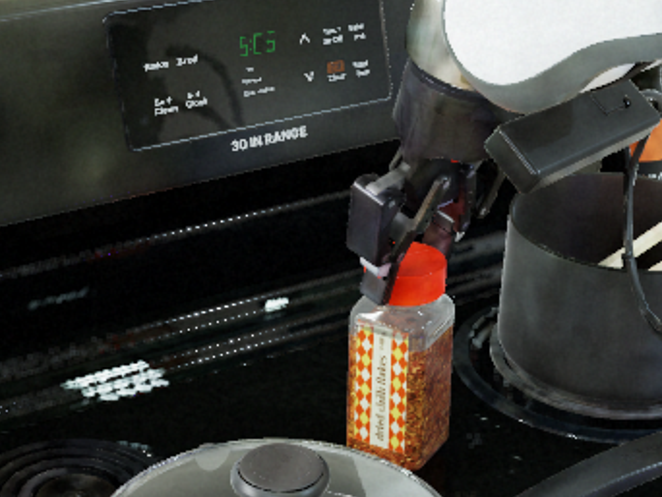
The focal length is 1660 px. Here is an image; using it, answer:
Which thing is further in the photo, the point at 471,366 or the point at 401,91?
the point at 471,366

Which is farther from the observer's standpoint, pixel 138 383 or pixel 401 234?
pixel 138 383

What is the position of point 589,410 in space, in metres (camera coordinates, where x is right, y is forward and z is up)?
(0.190, 1.224, -0.119)

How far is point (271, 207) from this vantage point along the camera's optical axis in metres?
1.33

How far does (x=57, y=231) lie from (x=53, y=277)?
42 millimetres

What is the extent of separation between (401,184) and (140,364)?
1.023 ft

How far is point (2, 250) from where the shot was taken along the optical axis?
4.040 feet

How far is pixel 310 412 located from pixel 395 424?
10.9 centimetres

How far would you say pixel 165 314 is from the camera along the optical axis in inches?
50.77

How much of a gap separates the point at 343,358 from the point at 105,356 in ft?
0.61

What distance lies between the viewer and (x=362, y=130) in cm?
130.2

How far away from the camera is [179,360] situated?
1268 mm

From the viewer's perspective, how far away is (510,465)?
3.858 ft

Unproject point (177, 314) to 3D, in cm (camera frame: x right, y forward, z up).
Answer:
(-11.9, 129.2, -5.1)

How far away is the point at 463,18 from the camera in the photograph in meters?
0.84

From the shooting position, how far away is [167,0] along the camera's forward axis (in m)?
1.19

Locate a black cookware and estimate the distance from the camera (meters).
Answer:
(602,468), 0.977 meters

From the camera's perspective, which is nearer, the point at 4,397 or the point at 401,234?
the point at 401,234
